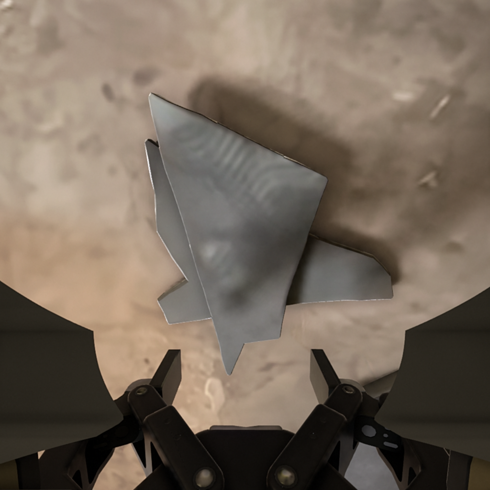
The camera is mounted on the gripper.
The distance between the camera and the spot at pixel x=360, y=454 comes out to twenty-four centimetres.
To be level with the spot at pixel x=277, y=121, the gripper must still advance four centimetres.
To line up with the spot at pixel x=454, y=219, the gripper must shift right.
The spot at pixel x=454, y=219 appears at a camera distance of twenty-two centimetres.
